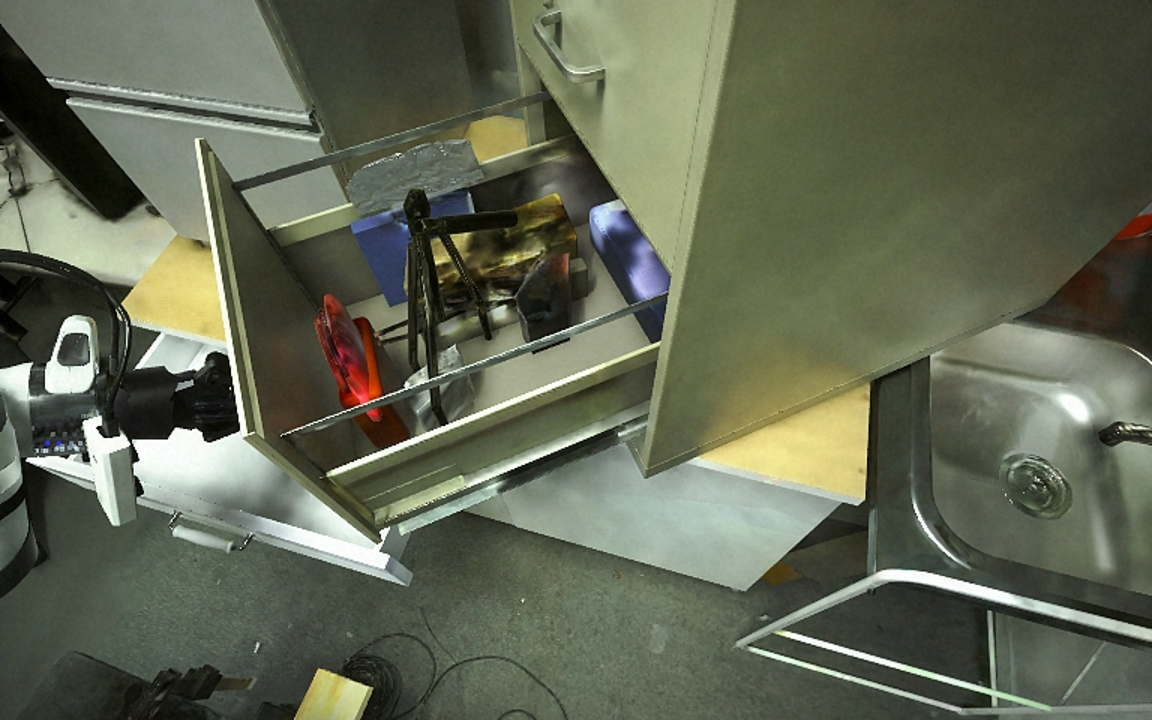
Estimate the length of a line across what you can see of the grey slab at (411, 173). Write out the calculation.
Actual size ≈ 15.4 cm
Endpoints: (348, 193), (475, 154)
Size in pixels = √((475 − 348)² + (193 − 154)²) = 133 px
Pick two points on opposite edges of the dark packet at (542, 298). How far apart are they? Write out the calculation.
Actual size ≈ 6.8 cm
Endpoints: (516, 300), (571, 297)
Size in pixels = √((571 − 516)² + (300 − 297)²) = 55 px
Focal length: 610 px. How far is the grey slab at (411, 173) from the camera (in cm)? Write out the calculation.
Distance from the camera = focal length × actual size ÷ size in pixels = 610 × 15.4 ÷ 133 = 70.6 cm
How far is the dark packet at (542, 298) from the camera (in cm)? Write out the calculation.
Distance from the camera = focal length × actual size ÷ size in pixels = 610 × 6.8 ÷ 55 = 75.4 cm
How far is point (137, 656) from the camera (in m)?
1.579
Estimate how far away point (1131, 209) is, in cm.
77.7
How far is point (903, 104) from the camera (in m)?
0.408
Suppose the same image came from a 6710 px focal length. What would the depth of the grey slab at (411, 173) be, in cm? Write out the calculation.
Distance from the camera = focal length × actual size ÷ size in pixels = 6710 × 15.4 ÷ 133 = 776.9 cm
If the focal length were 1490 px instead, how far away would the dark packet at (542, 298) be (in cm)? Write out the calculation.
Distance from the camera = focal length × actual size ÷ size in pixels = 1490 × 6.8 ÷ 55 = 184.2 cm
